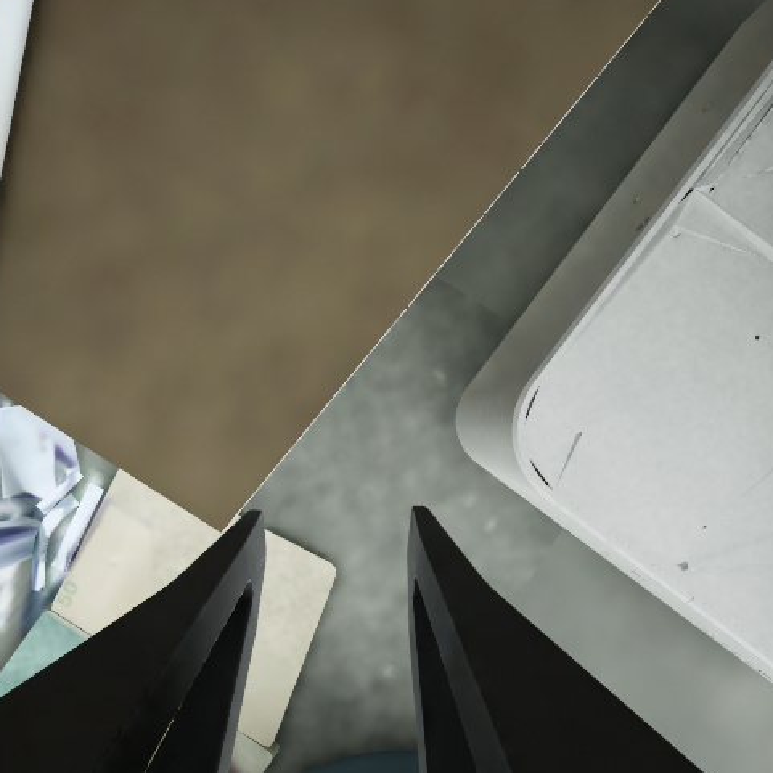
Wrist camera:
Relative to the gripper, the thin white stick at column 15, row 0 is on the left.
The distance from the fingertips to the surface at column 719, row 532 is 0.291 m.
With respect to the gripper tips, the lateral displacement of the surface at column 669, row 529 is 0.183 m to the right.
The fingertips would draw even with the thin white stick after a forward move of 0.165 m.
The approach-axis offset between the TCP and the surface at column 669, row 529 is 0.147 m.
